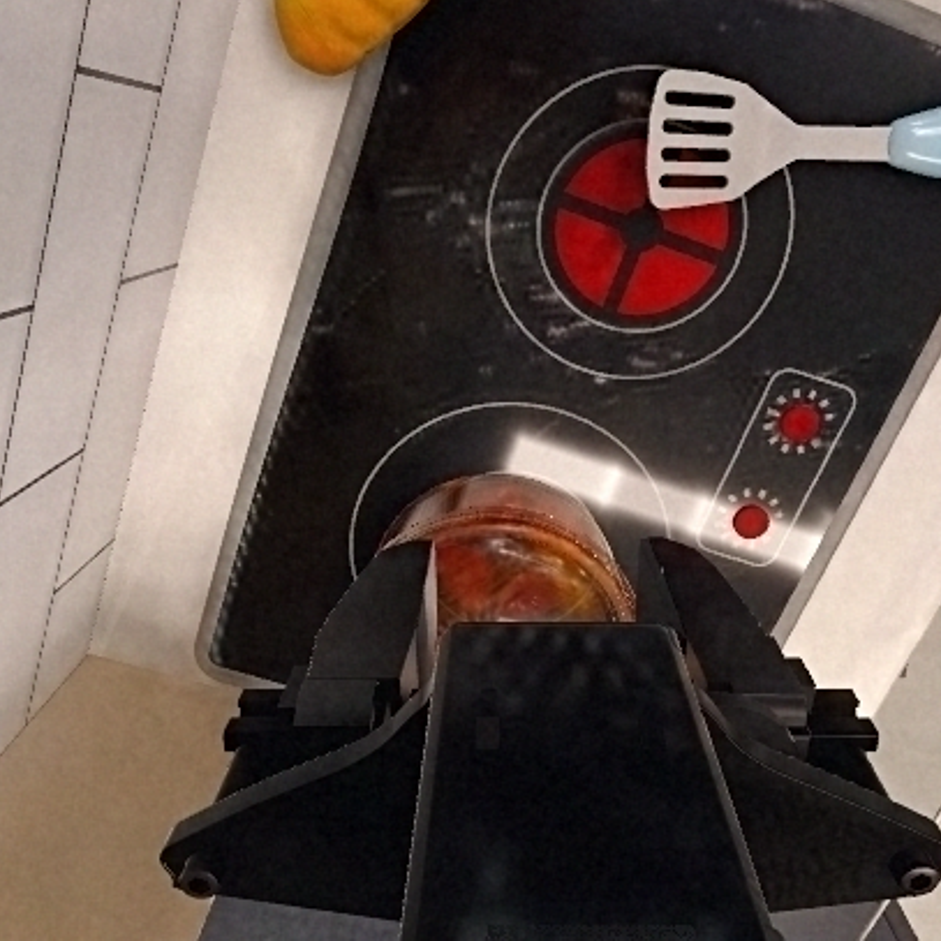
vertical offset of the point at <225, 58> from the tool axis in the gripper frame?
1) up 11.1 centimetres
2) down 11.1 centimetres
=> 1)
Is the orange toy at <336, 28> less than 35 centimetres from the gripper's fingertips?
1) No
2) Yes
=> 2)
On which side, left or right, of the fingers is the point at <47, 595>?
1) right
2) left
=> 2)
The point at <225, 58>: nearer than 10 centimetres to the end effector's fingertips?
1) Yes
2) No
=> 2)
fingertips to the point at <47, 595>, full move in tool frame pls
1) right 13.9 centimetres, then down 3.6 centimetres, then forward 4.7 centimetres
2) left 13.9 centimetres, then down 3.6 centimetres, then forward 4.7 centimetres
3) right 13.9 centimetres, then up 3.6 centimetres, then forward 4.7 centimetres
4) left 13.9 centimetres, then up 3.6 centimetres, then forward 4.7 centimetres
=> 2)
